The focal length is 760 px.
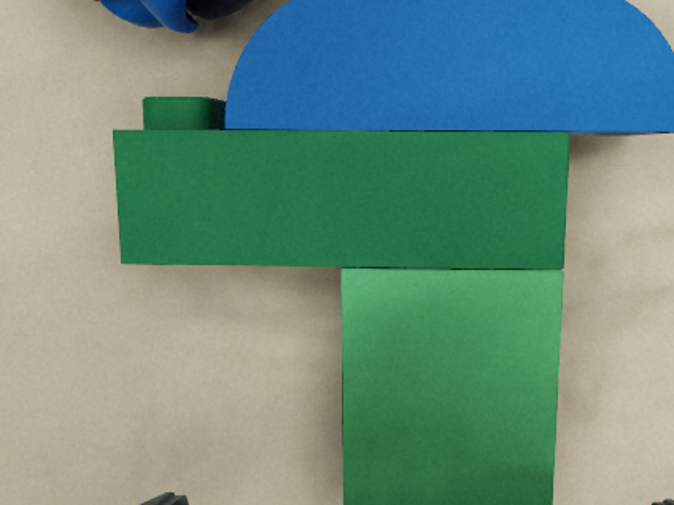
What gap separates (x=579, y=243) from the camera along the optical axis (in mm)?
137

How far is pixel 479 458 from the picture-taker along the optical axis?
0.111 meters

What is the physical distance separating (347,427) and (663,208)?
70 millimetres

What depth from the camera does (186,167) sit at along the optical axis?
110 millimetres

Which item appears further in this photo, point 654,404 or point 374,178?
point 654,404

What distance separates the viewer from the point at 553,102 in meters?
0.103

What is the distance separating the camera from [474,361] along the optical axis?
10.9cm

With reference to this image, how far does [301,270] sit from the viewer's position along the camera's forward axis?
143 mm

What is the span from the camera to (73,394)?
0.152m

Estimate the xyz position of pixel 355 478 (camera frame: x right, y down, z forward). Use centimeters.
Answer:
(0.3, 3.4, 11.3)

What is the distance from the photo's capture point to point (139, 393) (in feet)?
0.493

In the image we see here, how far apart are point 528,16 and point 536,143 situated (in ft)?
0.055

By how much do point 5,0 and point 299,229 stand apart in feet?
0.246

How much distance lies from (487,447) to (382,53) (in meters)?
0.058

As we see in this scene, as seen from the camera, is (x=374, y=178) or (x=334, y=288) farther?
(x=334, y=288)

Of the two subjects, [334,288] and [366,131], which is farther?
[334,288]

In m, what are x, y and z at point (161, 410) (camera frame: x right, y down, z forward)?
(-0.034, 0.031, 0.150)

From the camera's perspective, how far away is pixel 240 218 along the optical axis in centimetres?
11.0

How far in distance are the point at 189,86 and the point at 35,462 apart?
0.263 ft

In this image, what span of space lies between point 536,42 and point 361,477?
67 mm

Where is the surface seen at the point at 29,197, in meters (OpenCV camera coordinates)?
(-0.057, -0.010, 0.147)
